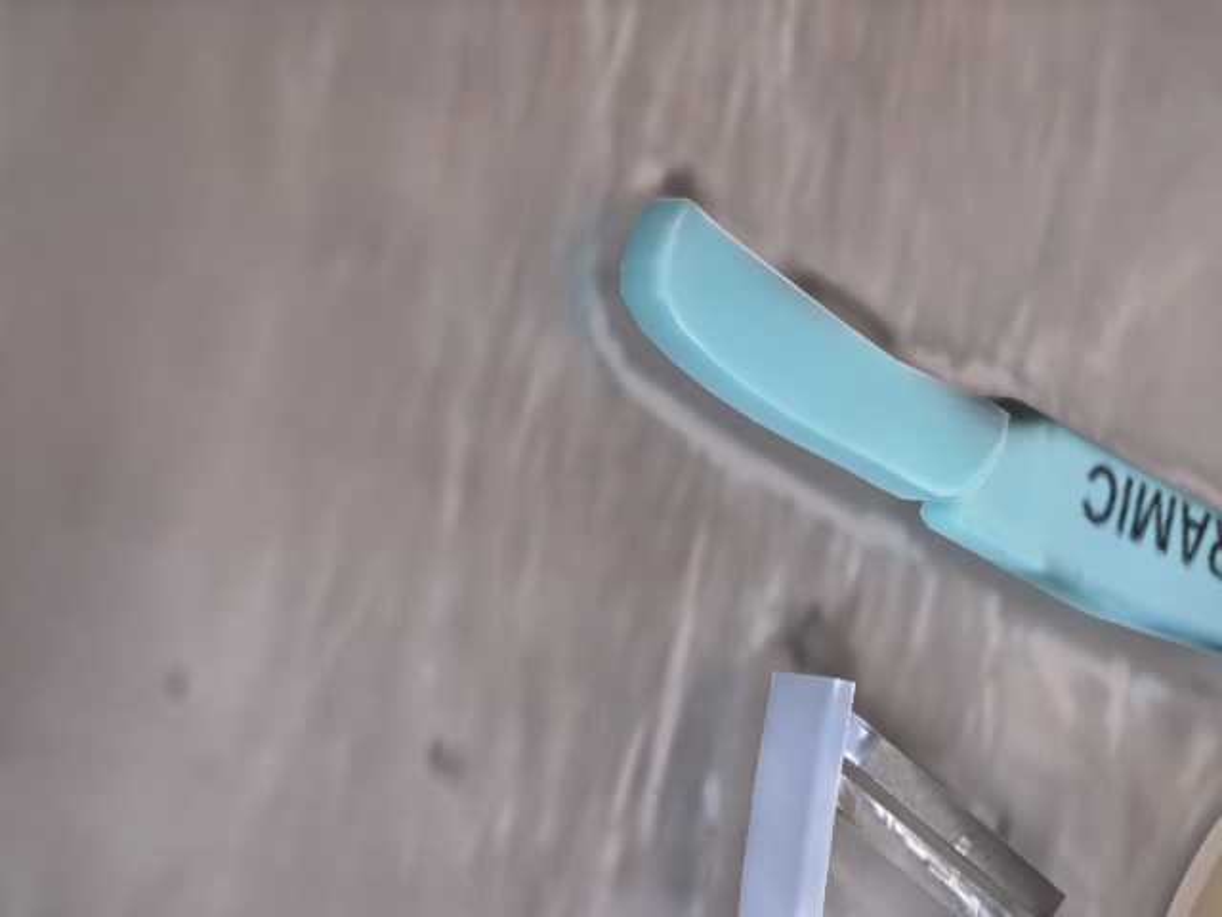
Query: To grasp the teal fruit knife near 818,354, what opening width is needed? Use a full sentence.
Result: The teal fruit knife near 818,354 measures 1.6 centimeters across.
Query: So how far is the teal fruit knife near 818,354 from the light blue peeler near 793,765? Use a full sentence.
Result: The straight-line distance between the teal fruit knife near 818,354 and the light blue peeler near 793,765 is 5.1 centimeters.
